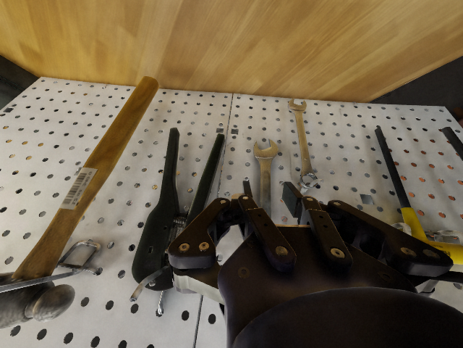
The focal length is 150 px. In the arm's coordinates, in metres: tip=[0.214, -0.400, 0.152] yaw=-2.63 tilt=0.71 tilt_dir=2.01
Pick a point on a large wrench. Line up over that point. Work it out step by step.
Large wrench: pixel (265, 170)
Spot straight below the gripper: (263, 79)
Gap right in the picture: about 0.005 m
Gap up in the picture: about -0.020 m
Picture right, in the arm's axes = (cos(yaw), sin(yaw)) = (cos(-2.63), sin(-2.63)) = (-0.872, -0.490)
Picture up, in the arm's axes = (-sin(yaw), cos(yaw)) = (0.490, -0.872)
Move = gap right * picture right + gap up * picture up = 0.005 * (-0.872, -0.490) + (-0.020) * (0.490, -0.872) = (-0.014, 0.015) m
Target = tip + move = (0.214, -0.400) + (-0.014, 0.015) = (0.200, -0.385) m
Distance to move = sqrt((-0.014)^2 + 0.015^2) = 0.021 m
Lined up before moving (within 0.02 m)? 0.021 >= 0.02, so no
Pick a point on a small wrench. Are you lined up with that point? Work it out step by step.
Small wrench: pixel (291, 106)
Spot straight below the gripper: (263, 79)
Gap right in the picture: about 0.045 m
Gap up in the picture: about -0.005 m
Picture right, in the arm's axes = (cos(yaw), sin(yaw)) = (cos(-2.63), sin(-2.63)) = (-0.872, -0.490)
Picture up, in the arm's axes = (-sin(yaw), cos(yaw)) = (0.490, -0.872)
Move = gap right * picture right + gap up * picture up = 0.045 * (-0.872, -0.490) + (-0.005) * (0.490, -0.872) = (-0.042, -0.018) m
Target = tip + move = (0.214, -0.400) + (-0.042, -0.018) = (0.172, -0.418) m
Distance to move = sqrt((-0.042)^2 + (-0.018)^2) = 0.046 m
Lined up (within 0.02 m)? 0.046 >= 0.02, so no
